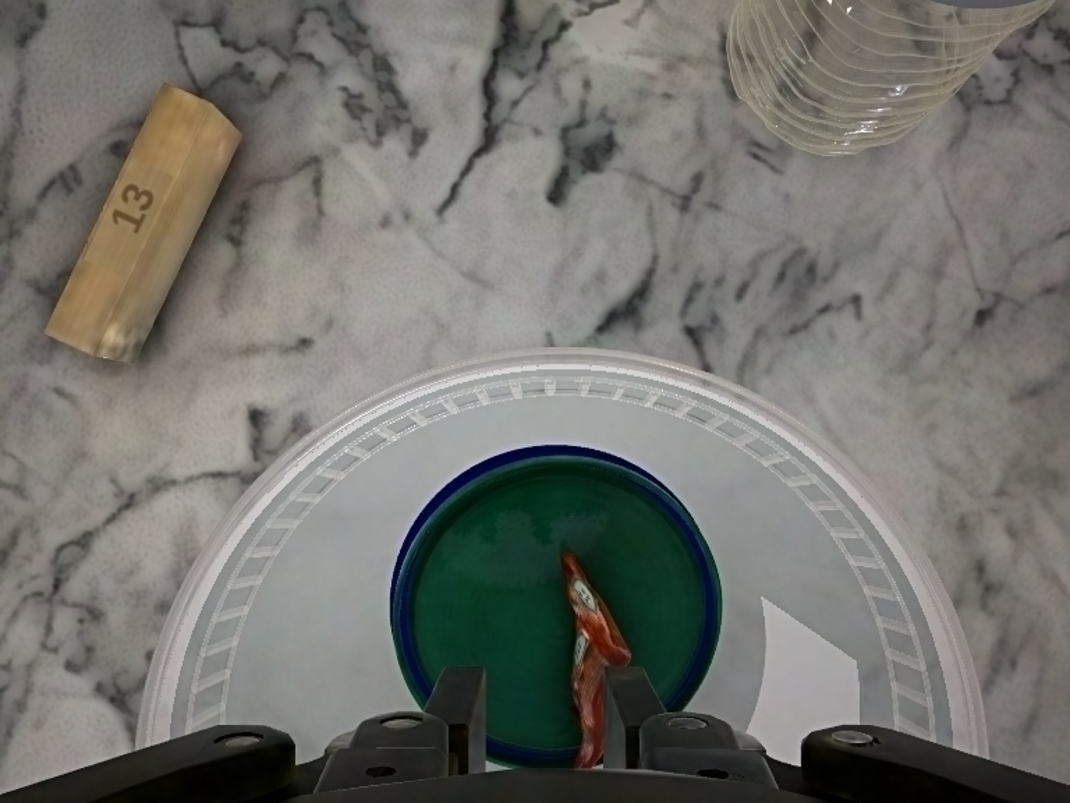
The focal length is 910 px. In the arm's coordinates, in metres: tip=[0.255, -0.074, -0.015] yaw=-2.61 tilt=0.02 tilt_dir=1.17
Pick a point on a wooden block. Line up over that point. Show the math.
Wooden block: at (149, 220)
Going straight down, the gripper lands at: (544, 628)
Gap right in the picture: about -0.104 m
Gap up in the picture: about 0.107 m
Picture right, in the arm's axes = (cos(yaw), sin(yaw)) = (cos(-2.61), sin(-2.61)) = (-0.862, -0.507)
Picture up, in the arm's axes = (-sin(yaw), cos(yaw)) = (0.507, -0.862)
Move = gap right * picture right + gap up * picture up = -0.104 * (-0.862, -0.507) + 0.107 * (0.507, -0.862) = (0.144, -0.040) m
New position = tip + move = (0.255, -0.074) + (0.144, -0.040) = (0.399, -0.114) m
Length of the move = sqrt(0.144^2 + (-0.040)^2) = 0.149 m
Lined up before moving (within 0.02 m)? 0.149 >= 0.02, so no
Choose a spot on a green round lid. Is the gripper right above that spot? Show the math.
Green round lid: at (537, 512)
Going straight down, the gripper lands at: (544, 628)
Gap right in the picture: about -0.001 m
Gap up in the picture: about 0.031 m
Picture right, in the arm's axes = (cos(yaw), sin(yaw)) = (cos(-2.61), sin(-2.61)) = (-0.862, -0.507)
Picture up, in the arm's axes = (-sin(yaw), cos(yaw)) = (0.507, -0.862)
Move = gap right * picture right + gap up * picture up = -0.001 * (-0.862, -0.507) + 0.031 * (0.507, -0.862) = (0.017, -0.026) m
New position = tip + move = (0.255, -0.074) + (0.017, -0.026) = (0.272, -0.100) m
Length of the move = sqrt(0.017^2 + (-0.026)^2) = 0.031 m
Lined up (within 0.02 m)? 0.031 >= 0.02, so no
